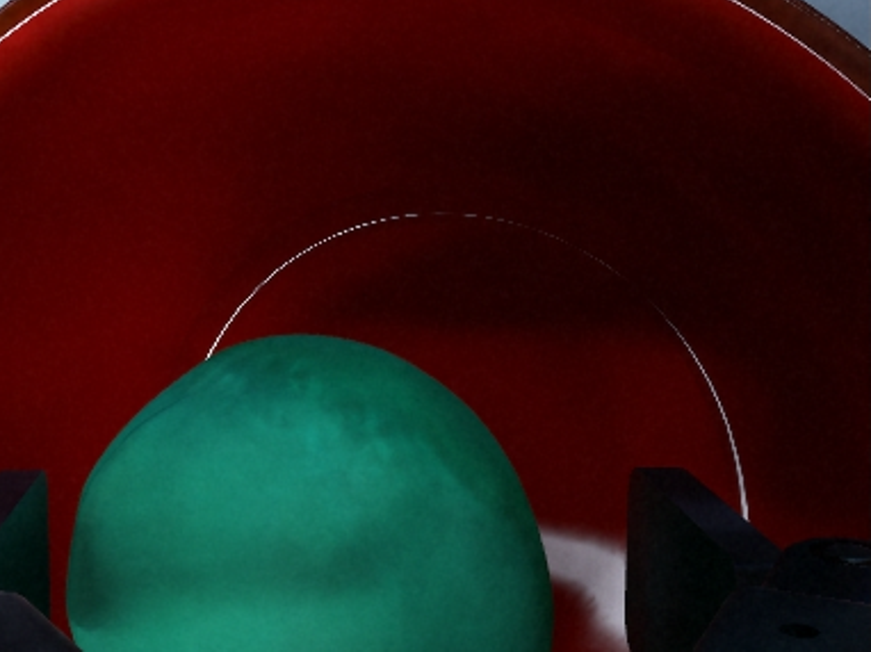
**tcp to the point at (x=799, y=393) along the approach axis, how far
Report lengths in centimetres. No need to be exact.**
1

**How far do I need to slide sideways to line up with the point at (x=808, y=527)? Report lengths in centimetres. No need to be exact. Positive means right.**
6

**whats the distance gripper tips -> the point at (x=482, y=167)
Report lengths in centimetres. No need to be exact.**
6

